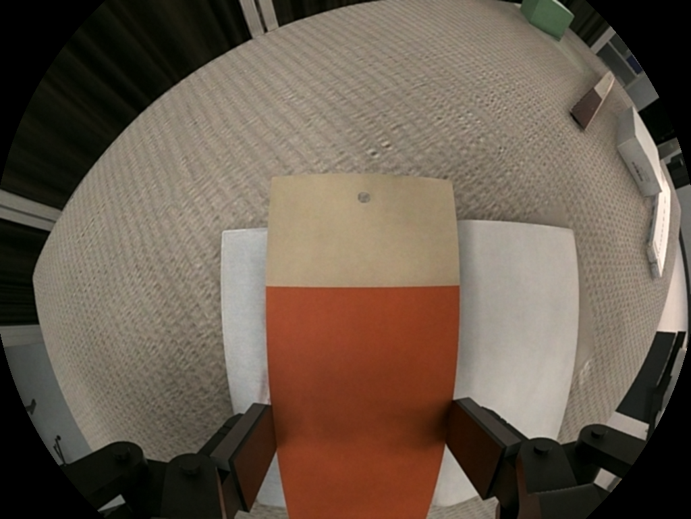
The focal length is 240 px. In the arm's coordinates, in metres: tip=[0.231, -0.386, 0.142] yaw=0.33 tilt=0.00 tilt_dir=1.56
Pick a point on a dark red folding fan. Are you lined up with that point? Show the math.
Dark red folding fan: at (577, 113)
Where the gripper would land: (357, 380)
Error right in the picture: about 0.257 m
Error up in the picture: about 0.238 m
Picture right, in the arm's axes = (cos(yaw), sin(yaw)) = (cos(0.33), sin(0.33)) = (0.946, 0.324)
Picture up, in the arm's axes = (-sin(yaw), cos(yaw)) = (-0.324, 0.946)
Move = error right * picture right + error up * picture up = 0.257 * (0.946, 0.324) + 0.238 * (-0.324, 0.946) = (0.166, 0.308) m
New position = tip + move = (0.231, -0.386) + (0.166, 0.308) = (0.397, -0.078) m
Distance to move = sqrt(0.166^2 + 0.308^2) = 0.350 m
Lined up (within 0.02 m)? 0.350 >= 0.02, so no
